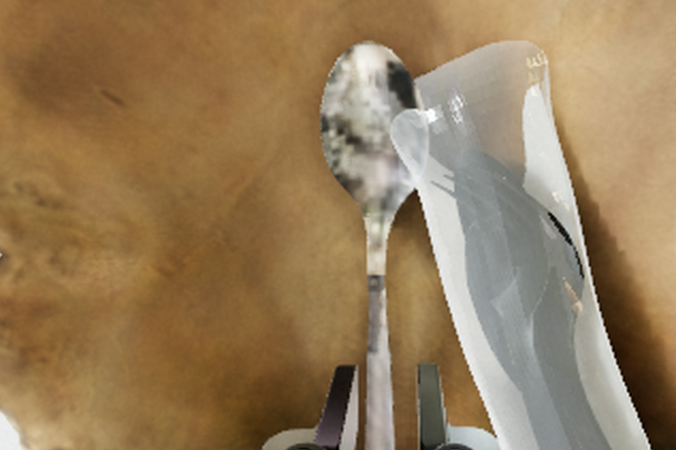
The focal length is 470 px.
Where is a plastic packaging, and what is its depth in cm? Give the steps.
Pixel: (521, 374)
Endpoints: (454, 323), (592, 286)
Size in the image = √((592 - 454)² + (323 - 286)²) = 143 px
Actual size ≈ 4.3 cm
Depth = focal length × actual size / size in the image = 470 × 4.3 / 143 = 14.1 cm
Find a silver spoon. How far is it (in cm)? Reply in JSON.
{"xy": [387, 182], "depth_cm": 15.4}
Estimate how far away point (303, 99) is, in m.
0.14
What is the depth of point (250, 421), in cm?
16.2
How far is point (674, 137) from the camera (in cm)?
12.3
